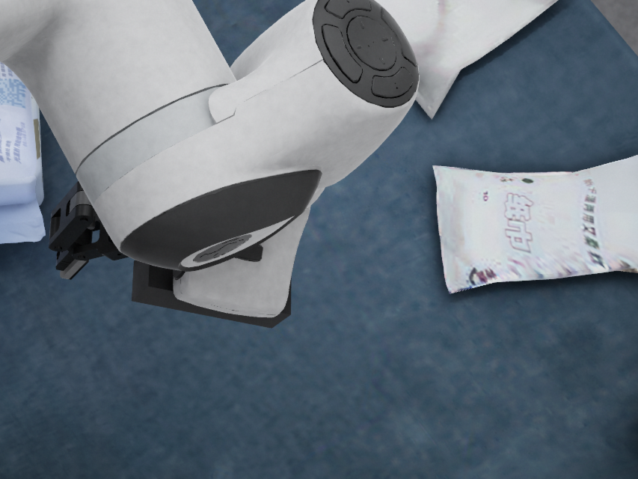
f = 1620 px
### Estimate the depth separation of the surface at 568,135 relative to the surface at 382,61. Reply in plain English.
Just about 0.59 m.

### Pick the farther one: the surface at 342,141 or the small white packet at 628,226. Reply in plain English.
Looks like the small white packet at 628,226.

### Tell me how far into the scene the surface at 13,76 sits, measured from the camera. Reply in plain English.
Somewhere near 1.25 m.

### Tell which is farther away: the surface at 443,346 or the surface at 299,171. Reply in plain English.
The surface at 443,346 is the more distant one.

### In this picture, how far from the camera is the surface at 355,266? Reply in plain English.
That's 1.34 m.

